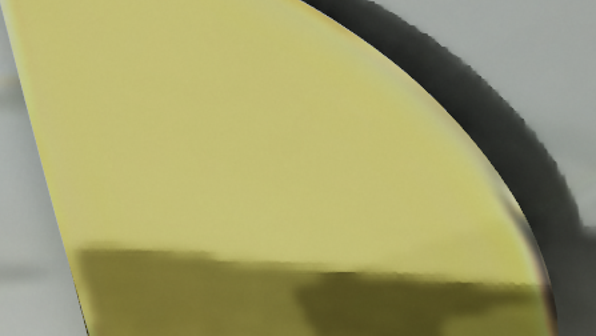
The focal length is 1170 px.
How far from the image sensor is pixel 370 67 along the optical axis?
129mm

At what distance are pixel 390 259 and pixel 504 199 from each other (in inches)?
0.73

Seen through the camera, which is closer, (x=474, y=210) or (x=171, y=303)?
(x=474, y=210)

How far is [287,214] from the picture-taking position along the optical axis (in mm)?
146

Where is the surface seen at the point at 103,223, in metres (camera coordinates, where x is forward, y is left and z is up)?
(0.156, 0.026, -0.007)

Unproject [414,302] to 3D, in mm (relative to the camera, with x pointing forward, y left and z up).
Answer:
(150, -15, -17)

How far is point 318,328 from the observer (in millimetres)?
159

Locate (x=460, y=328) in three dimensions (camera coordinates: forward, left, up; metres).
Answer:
(0.151, -0.021, -0.021)

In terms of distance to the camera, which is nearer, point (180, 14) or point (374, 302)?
point (180, 14)

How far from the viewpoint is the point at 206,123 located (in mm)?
140

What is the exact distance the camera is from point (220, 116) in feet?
0.456

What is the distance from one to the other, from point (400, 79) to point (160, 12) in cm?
2.8

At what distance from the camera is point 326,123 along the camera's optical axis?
0.445 feet

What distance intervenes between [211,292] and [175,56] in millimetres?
39

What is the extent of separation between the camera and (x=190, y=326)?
0.543ft

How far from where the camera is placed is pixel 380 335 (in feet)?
0.513

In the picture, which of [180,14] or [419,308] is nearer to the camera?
[180,14]

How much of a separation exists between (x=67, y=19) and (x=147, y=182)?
0.024 m

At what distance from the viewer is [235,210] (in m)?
0.148
